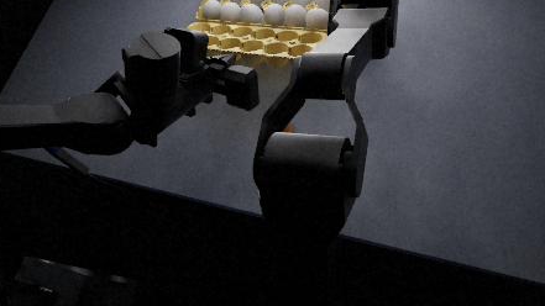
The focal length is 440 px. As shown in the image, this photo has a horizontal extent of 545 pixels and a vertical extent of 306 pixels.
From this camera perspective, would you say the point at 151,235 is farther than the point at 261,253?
Yes

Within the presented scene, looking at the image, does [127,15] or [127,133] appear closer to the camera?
[127,133]

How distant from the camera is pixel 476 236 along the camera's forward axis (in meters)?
0.567

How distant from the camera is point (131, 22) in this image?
36.50 inches

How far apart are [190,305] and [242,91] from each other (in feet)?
2.105

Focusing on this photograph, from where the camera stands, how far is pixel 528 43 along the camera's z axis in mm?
647

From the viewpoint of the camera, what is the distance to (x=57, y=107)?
516 millimetres

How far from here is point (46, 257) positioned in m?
1.683

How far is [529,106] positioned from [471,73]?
0.095 metres

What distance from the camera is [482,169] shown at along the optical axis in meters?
0.597

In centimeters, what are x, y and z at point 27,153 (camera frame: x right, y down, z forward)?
(-47.5, 0.1, 86.8)

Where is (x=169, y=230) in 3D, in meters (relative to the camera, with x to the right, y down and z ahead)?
(-0.363, 0.273, 1.569)

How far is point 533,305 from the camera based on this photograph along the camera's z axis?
1149 mm

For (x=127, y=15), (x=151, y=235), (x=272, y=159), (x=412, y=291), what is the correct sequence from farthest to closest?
(x=151, y=235) → (x=412, y=291) → (x=127, y=15) → (x=272, y=159)

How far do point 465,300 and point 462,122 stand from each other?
77.4 cm

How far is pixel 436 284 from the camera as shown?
124.0cm

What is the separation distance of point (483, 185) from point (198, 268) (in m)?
1.095

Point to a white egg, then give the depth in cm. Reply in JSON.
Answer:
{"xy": [316, 19], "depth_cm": 72.0}
